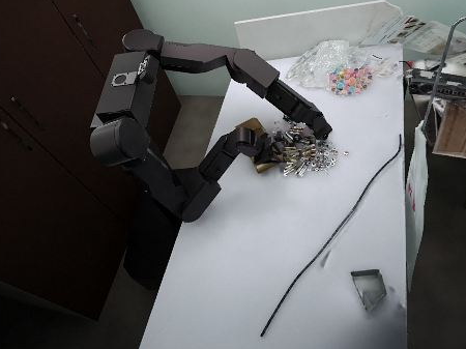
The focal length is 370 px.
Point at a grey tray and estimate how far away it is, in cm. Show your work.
Position in the image: (366, 286)
Endpoints: (358, 291), (383, 281)
Size in pixels = √((383 - 358)² + (291 - 281)²) = 27 px
Real size ≈ 7.8 cm
Depth = focal length × real size / size in pixels = 370 × 7.8 / 27 = 106.9 cm
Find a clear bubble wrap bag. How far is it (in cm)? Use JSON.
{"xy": [309, 69], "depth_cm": 167.1}
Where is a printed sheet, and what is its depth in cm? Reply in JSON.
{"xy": [394, 30], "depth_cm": 163.6}
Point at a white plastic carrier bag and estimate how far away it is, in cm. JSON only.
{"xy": [414, 199], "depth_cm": 120.1}
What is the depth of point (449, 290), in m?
1.71
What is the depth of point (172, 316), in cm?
117.5
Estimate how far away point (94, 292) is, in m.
1.92
